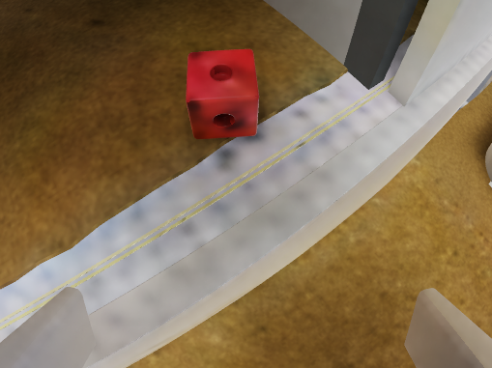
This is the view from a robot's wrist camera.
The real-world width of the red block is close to 1.3 inches.
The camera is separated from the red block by 6.0 inches.
